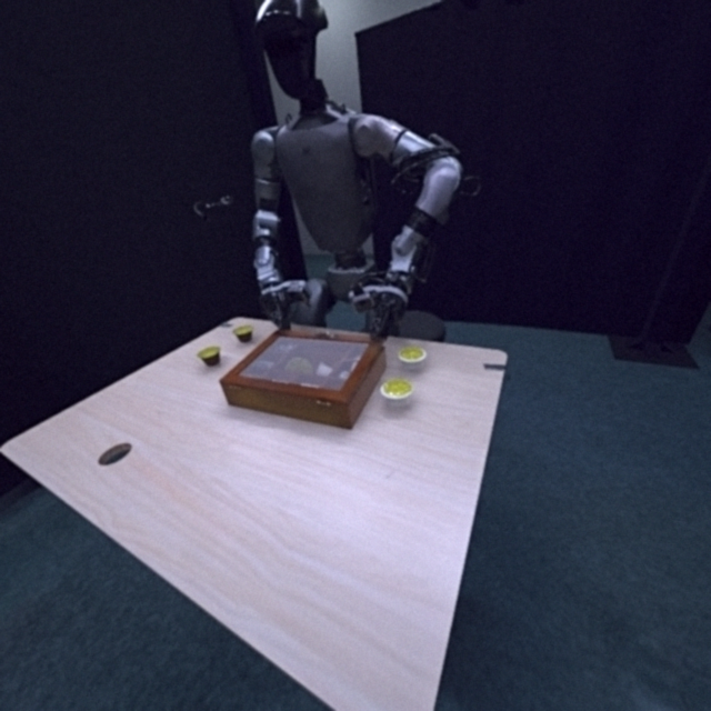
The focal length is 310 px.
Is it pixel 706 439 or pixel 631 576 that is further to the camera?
pixel 706 439

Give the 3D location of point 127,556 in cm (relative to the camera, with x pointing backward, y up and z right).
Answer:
(-100.9, -64.9, -73.8)

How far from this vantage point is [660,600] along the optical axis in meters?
0.760

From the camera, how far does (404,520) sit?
365mm

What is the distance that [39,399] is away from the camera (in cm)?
118.7

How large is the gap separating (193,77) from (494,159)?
1630mm

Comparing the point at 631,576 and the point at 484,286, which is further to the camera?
the point at 484,286

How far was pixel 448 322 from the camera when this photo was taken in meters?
2.203

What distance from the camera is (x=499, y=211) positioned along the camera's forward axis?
1.776 metres

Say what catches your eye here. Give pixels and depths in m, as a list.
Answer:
- brown wooden compartment box [307, 361]: 0.592 m
- white capsule [401, 390]: 0.521 m

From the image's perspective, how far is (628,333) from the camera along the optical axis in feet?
5.778

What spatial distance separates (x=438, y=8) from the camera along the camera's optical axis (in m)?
1.460

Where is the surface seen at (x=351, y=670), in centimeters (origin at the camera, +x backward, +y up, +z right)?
(-26.0, -26.3, -0.3)

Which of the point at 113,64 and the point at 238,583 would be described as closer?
the point at 238,583

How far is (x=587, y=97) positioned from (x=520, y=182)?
1.275ft

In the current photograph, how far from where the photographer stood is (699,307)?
155.5 centimetres

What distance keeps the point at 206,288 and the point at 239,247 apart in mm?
378

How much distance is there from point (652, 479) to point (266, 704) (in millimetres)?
1277
